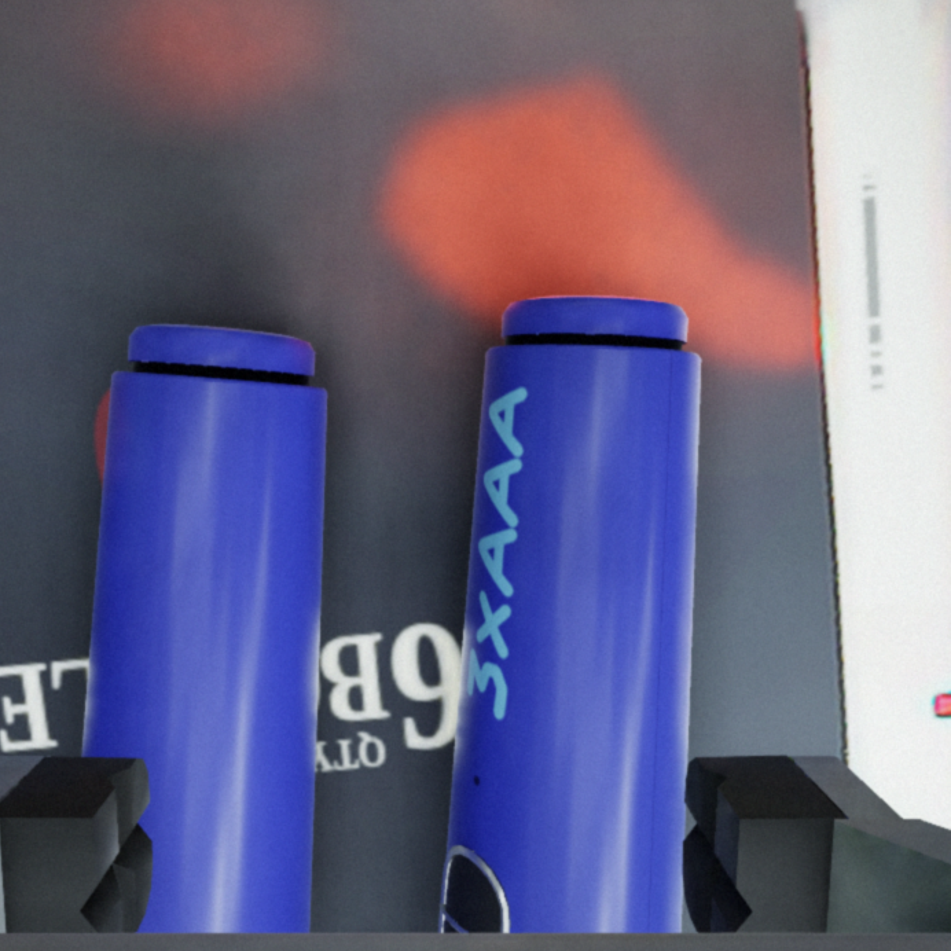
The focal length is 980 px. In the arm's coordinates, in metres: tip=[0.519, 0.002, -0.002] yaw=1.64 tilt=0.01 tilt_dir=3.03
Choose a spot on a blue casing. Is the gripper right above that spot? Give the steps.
Blue casing: pixel (599, 400)
Where the gripper would land: (418, 645)
Gap right in the image ≈ 0.024 m
Gap up in the image ≈ 0.043 m
Image right, in the arm's axes = (cos(yaw), sin(yaw)) = (cos(1.64), sin(1.64)) = (-0.069, 0.998)
Image up, in the arm's axes = (-sin(yaw), cos(yaw)) = (-0.998, -0.069)
Move = gap right × image right + gap up × image up = 0.024 × (-0.069, 0.998) + 0.043 × (-0.998, -0.069) = (-0.045, 0.021) m
New position = tip + move = (0.519, 0.002) + (-0.045, 0.021) = (0.474, 0.023) m
Distance to move = √((-0.045)² + 0.021²) = 0.050 m
Lined up (within 0.02 m)? 0.050 ≥ 0.02, so no
